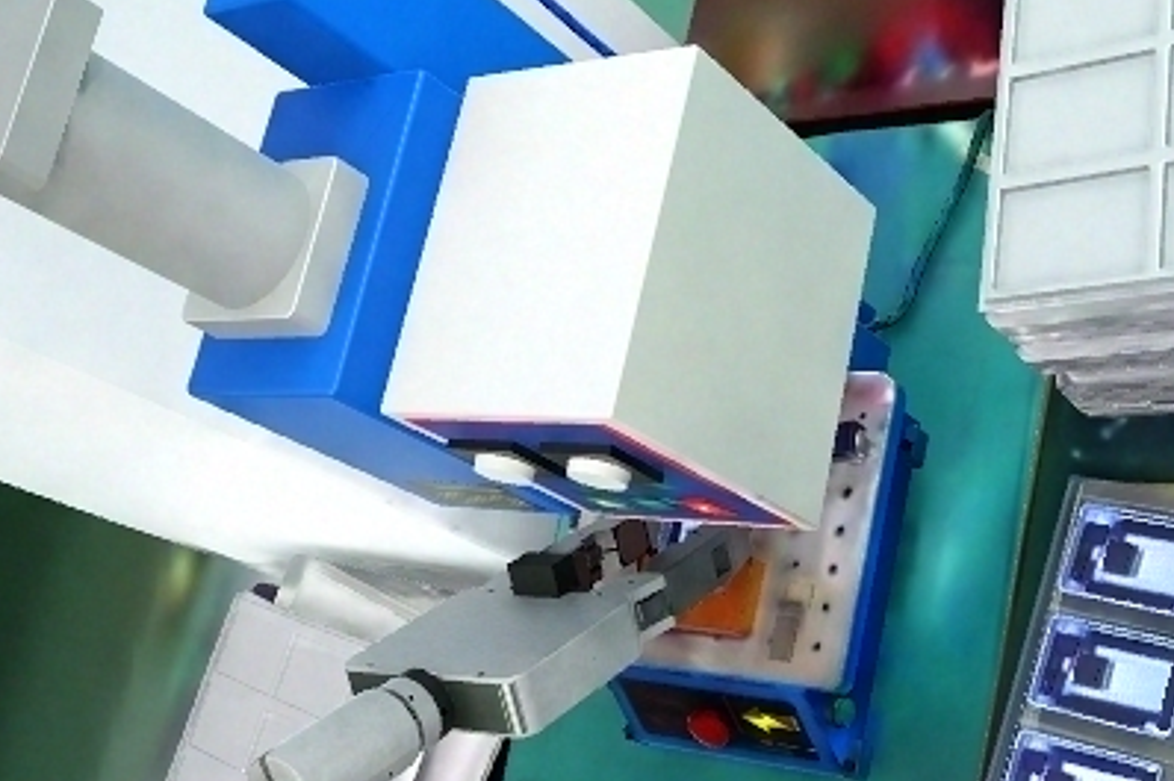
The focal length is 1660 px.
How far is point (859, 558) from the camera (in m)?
1.182
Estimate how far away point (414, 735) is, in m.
0.971
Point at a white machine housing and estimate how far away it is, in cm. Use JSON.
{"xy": [665, 257], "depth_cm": 82.8}
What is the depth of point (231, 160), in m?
0.851
